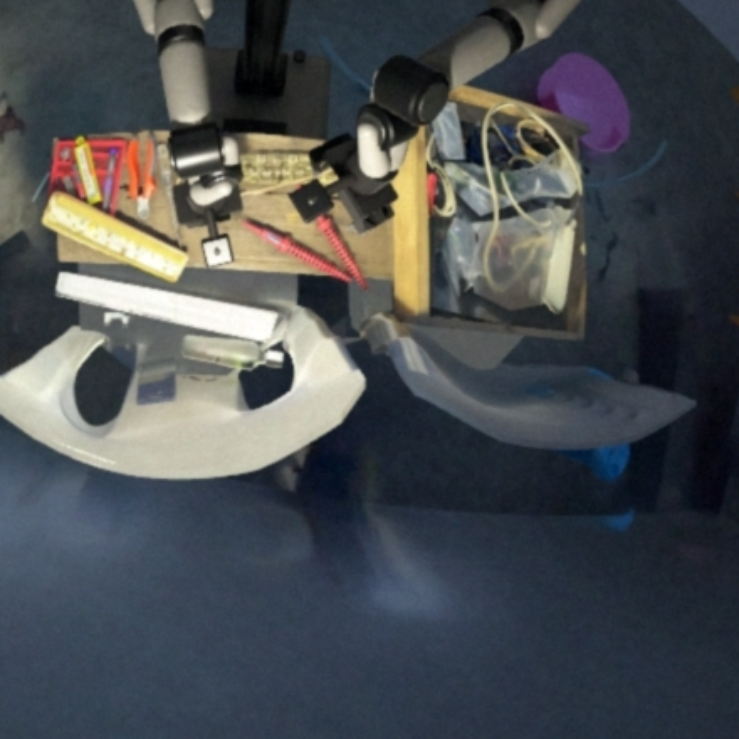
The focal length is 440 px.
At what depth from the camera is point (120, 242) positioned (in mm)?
672

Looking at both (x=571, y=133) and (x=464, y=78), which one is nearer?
(x=464, y=78)

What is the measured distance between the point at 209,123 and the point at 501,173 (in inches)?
19.42

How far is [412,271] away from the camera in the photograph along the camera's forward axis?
2.384 feet

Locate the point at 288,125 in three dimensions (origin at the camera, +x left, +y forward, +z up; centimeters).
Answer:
(24.8, 121.5, 75.7)

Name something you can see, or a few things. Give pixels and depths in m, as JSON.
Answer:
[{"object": "red tool tray", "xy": [99, 151], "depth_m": 0.633}, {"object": "yellow plastic cover", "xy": [145, 254], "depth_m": 0.692}, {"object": "clear plastic bags", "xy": [519, 256], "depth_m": 0.758}, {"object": "long white bar", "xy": [157, 301], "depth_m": 0.741}, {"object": "clear bottle", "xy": [193, 350], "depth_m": 0.764}, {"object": "clear plastic bag", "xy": [454, 252], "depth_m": 0.735}]

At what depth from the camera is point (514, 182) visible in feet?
2.294

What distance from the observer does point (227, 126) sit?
3.804ft

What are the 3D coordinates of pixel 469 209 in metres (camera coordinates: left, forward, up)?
(-0.185, 0.753, 0.286)

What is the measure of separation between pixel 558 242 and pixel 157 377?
2.532 feet

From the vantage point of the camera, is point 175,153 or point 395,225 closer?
point 175,153

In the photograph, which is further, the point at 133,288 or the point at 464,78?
the point at 133,288

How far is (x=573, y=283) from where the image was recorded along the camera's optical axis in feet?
2.776

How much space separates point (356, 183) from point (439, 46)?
0.661ft

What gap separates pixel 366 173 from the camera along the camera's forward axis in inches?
19.20

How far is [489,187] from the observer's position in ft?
2.310

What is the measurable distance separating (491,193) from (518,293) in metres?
0.193

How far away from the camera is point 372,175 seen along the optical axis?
1.599 feet
